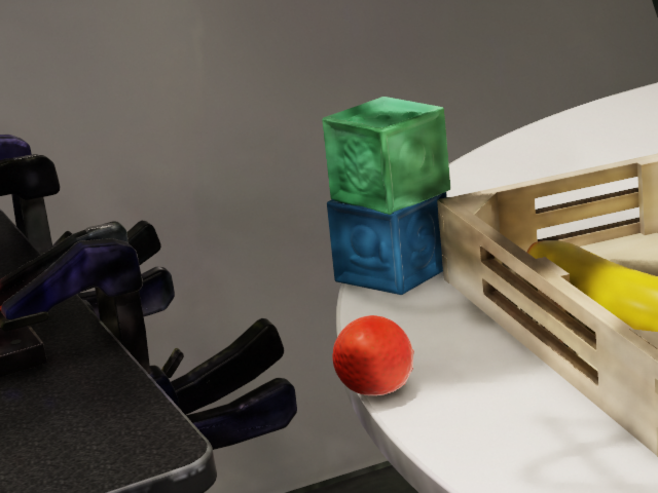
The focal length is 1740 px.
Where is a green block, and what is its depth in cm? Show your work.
Pixel: (379, 144)
Edges: (327, 161), (447, 149)
Size in the image = √((447 - 327)² + (161 - 149)²) = 121 px
True size ≈ 7.4 cm
Depth = focal length · true size / size in the image = 1740 · 7.4 / 121 = 106.4 cm
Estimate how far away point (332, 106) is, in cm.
225.2
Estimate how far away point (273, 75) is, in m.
2.205
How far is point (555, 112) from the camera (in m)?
2.399
